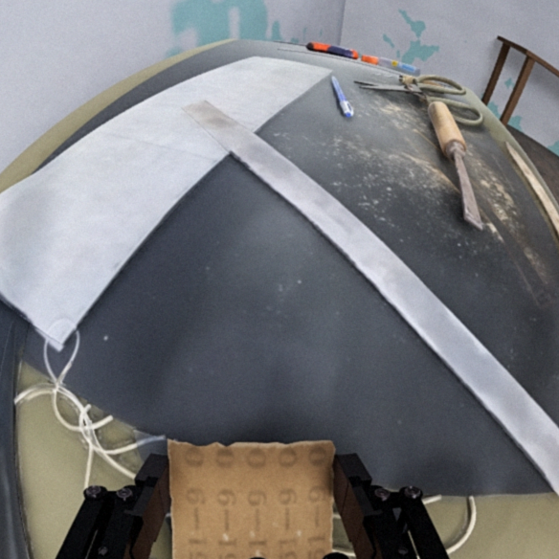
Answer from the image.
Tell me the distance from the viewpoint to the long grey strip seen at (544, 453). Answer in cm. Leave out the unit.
10.8
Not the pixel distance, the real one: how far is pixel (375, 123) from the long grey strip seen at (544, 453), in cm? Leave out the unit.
36.1
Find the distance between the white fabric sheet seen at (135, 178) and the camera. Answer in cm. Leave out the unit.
21.2
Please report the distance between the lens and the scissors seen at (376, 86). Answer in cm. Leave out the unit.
36.2
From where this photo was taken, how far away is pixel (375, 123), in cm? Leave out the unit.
31.3
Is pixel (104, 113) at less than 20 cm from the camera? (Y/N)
N.
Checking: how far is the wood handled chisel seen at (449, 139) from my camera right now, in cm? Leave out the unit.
26.2
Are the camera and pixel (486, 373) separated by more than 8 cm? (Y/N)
Y.
